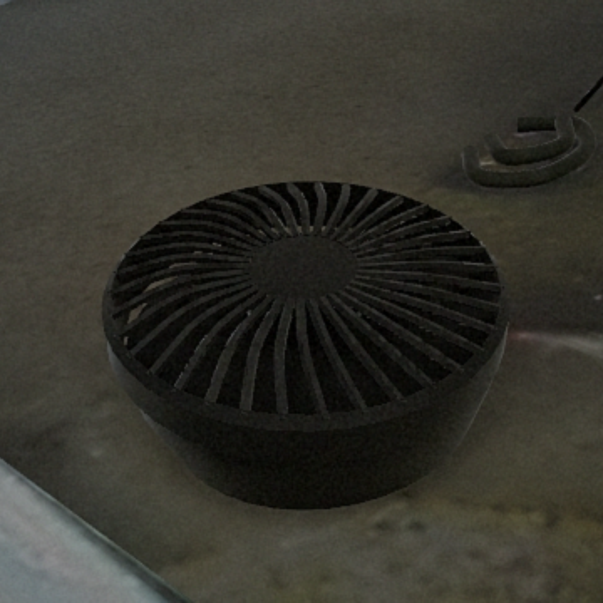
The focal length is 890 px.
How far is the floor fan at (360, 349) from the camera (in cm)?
41.9
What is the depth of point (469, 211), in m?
0.662
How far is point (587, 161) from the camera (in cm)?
69.8
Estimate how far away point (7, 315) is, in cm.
62.5
